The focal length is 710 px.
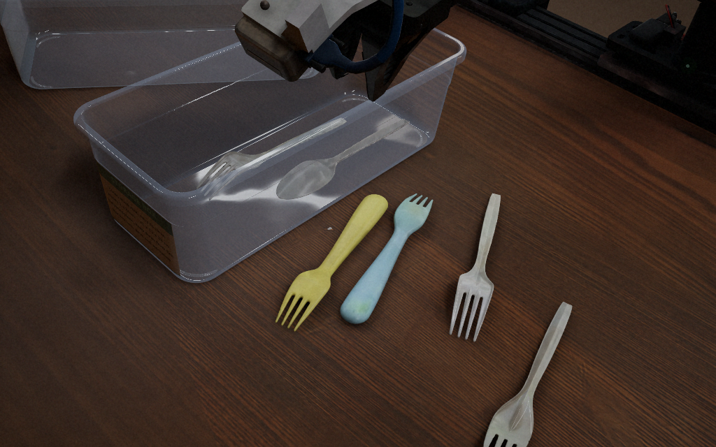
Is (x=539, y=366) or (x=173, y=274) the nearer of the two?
(x=539, y=366)

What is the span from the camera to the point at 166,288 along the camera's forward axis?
1.692ft

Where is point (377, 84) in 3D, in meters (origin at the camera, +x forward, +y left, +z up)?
(0.487, -0.014, 0.096)

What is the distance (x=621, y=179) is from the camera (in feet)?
2.176

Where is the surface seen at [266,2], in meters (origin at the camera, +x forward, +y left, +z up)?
(0.401, 0.052, 0.126)

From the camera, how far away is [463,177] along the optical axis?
2.108ft

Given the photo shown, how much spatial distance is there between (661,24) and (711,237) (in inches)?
11.13

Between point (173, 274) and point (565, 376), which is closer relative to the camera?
point (565, 376)

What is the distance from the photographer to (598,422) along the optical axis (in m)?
0.467

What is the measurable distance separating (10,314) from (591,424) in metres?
0.400

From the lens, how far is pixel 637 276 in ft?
1.872

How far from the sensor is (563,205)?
62.7cm

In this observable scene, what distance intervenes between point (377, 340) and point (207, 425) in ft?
0.427

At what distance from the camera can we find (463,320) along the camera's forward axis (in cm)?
50.9

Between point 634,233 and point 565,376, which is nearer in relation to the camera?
point 565,376

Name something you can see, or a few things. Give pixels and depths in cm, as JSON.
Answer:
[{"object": "light blue fork", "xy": [353, 313], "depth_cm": 50.4}, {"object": "white fork", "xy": [507, 426], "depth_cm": 45.4}, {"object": "yellow fork", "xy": [316, 288], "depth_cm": 51.3}]

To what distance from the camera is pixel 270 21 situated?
0.401m

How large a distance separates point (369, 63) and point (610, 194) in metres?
0.350
